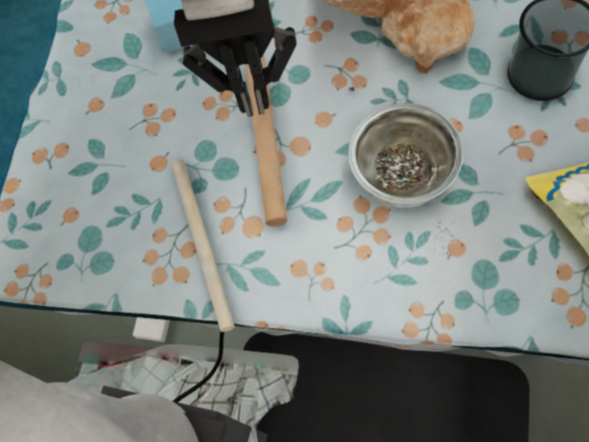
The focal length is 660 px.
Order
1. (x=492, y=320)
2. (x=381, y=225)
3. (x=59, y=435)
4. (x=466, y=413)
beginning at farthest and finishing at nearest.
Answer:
(x=466, y=413) → (x=381, y=225) → (x=492, y=320) → (x=59, y=435)

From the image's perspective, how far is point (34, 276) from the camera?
0.834 meters

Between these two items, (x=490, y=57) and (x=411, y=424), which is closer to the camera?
(x=490, y=57)

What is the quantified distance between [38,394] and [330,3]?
0.592 meters

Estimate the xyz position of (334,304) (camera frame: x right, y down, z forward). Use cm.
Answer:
(4.7, 9.8, 77.4)

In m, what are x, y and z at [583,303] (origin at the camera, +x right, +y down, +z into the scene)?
(0.327, 0.094, 0.739)

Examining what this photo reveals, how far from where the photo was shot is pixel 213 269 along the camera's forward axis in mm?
790

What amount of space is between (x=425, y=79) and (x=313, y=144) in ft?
0.577

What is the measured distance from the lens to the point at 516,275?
0.761 m

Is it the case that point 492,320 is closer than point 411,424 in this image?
Yes

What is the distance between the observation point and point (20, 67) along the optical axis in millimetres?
962

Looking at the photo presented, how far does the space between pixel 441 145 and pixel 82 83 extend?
51.0cm

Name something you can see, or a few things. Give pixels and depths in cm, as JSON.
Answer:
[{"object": "black cable", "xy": [201, 382], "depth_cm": 86.9}, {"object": "black cup", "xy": [567, 33], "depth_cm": 82.2}, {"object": "silver metal bowl", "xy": [418, 128], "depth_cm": 81.4}, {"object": "thin pale wooden stick", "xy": [204, 253], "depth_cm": 79.8}]

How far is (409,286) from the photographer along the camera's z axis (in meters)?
0.771

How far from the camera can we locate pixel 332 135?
858mm

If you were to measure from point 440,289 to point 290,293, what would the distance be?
17.7 centimetres

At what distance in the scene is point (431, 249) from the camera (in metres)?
0.785

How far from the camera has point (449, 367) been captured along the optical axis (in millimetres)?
1274
